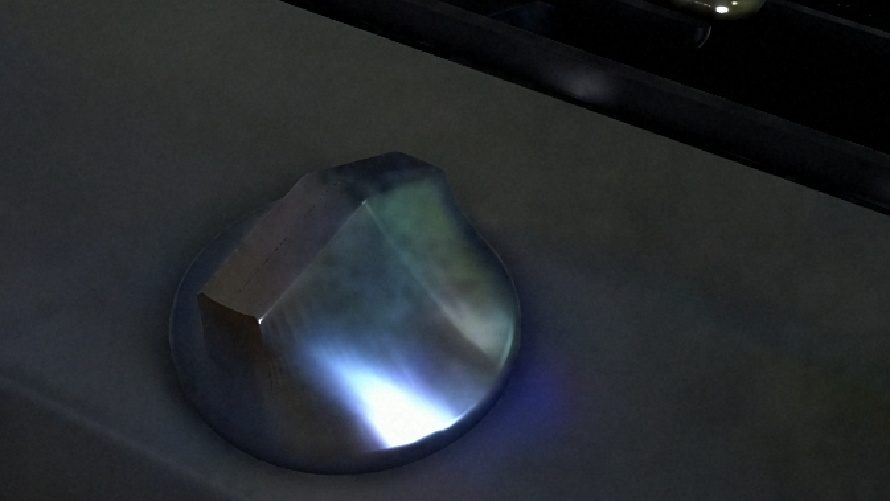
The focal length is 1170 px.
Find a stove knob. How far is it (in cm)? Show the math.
Pixel: (361, 309)
Edge pixels: (203, 421), (486, 240)
Apparent span = sqrt((486 - 203)^2 + (421 - 240)^2) = 336 px
Actual span: about 4.4 cm
Depth = focal length * actual span / apparent span = 1170 * 4.4 / 336 = 15.3 cm
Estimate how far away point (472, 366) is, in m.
0.152
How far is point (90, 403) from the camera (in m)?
0.152
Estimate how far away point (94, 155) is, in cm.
18.4
